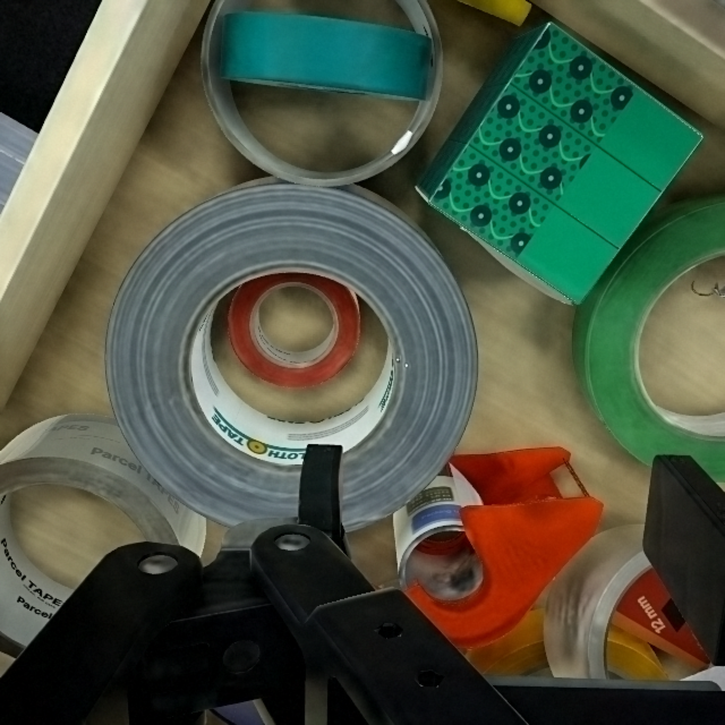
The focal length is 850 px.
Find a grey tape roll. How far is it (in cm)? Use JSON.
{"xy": [230, 445], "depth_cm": 32.5}
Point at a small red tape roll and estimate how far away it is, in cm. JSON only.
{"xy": [248, 327], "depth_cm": 34.2}
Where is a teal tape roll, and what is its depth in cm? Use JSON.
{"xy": [357, 71], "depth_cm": 26.7}
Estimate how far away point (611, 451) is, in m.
0.380
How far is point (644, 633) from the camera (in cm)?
38.8
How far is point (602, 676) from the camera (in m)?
0.330
